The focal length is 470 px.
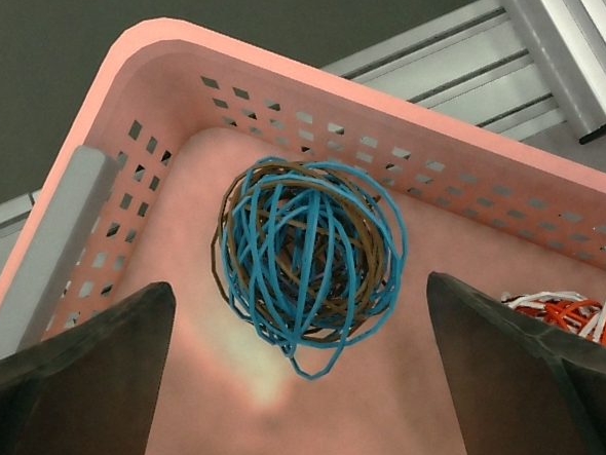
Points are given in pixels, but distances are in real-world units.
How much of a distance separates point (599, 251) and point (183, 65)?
0.711 ft

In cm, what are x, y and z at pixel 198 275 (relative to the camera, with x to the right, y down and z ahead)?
(-5.8, 2.7, 25.6)

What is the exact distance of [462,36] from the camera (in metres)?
0.29

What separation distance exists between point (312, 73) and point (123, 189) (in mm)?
107

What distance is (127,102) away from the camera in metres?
0.20

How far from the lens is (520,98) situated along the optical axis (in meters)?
0.27

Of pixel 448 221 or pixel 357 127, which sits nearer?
pixel 357 127

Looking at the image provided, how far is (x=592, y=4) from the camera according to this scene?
244 millimetres

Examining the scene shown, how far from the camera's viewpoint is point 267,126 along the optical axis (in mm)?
243

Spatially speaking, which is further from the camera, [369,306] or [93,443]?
[369,306]

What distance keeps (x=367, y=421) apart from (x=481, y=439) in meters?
0.14

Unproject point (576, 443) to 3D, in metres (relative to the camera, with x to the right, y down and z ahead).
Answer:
(0.042, 0.033, 0.071)

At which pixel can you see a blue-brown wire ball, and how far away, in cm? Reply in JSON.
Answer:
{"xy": [347, 203], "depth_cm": 19.3}

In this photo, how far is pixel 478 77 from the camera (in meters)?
0.28

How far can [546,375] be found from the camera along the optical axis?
7.9cm

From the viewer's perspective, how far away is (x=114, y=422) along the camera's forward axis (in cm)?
10.5

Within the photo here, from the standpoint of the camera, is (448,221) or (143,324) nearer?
(143,324)

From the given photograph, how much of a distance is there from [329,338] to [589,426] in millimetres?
132
